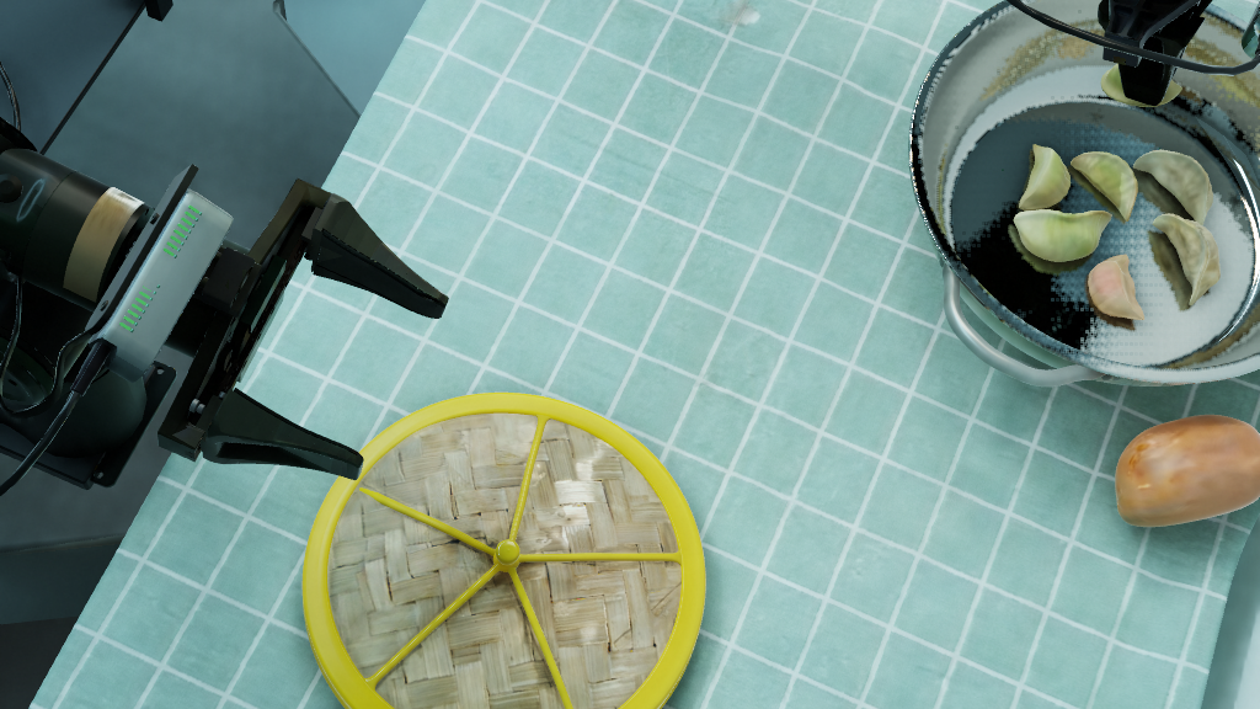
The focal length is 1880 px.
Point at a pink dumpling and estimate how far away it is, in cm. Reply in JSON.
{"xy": [1114, 287], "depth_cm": 114.3}
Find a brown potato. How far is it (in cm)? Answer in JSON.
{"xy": [1206, 474], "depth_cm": 104.8}
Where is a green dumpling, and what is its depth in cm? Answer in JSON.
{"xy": [1066, 236], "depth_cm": 114.8}
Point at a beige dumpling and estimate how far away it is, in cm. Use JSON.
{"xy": [1181, 233], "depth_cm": 115.9}
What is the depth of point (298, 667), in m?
1.017
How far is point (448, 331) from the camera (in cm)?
111.4
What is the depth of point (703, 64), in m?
1.214
